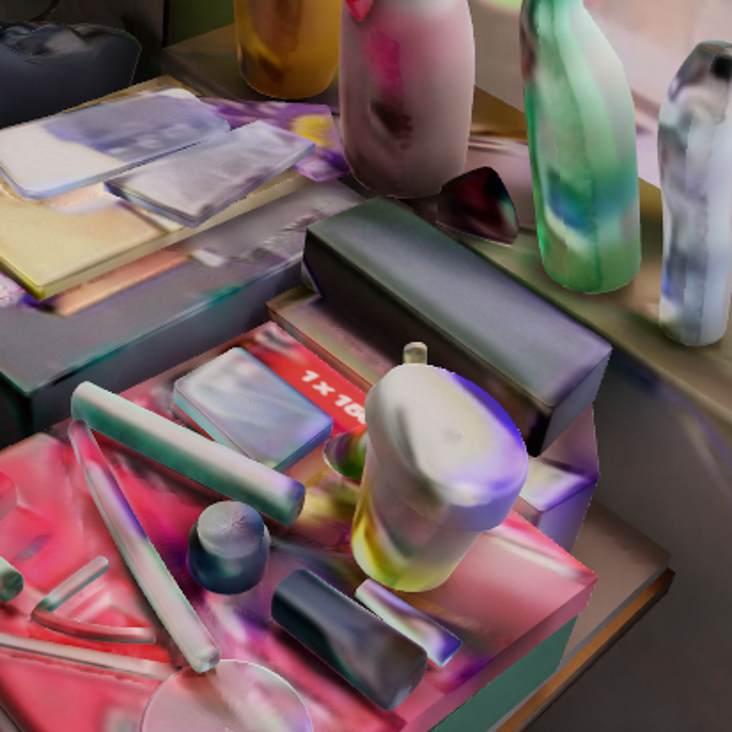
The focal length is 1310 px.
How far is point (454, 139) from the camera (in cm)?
71.8
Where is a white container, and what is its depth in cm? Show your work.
Position in the image: (433, 445)
Endpoints: (429, 590), (453, 372)
Size in the image = √((453 - 429)² + (590 - 372)²) = 219 px
Physical size ≈ 9.4 cm
Depth = focal length · physical size / size in the image = 1310 · 9.4 / 219 = 56.2 cm
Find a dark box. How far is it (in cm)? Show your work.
Position in the image: (410, 270)
Endpoints: (329, 216), (584, 410)
Size in the image = √((584 - 329)² + (410 - 216)²) = 320 px
Physical size ≈ 16.7 cm
Depth = focal length · physical size / size in the image = 1310 · 16.7 / 320 = 68.4 cm
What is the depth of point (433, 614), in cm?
54.9
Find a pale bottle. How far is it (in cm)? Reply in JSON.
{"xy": [692, 126], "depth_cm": 59.4}
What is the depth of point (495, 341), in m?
0.629
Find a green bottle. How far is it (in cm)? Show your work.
Position in the image: (591, 121)
Endpoints: (523, 93), (627, 82)
Size in the image = √((627 - 523)² + (93 - 82)²) = 105 px
Physical size ≈ 5.0 cm
Depth = focal length · physical size / size in the image = 1310 · 5.0 / 105 = 62.4 cm
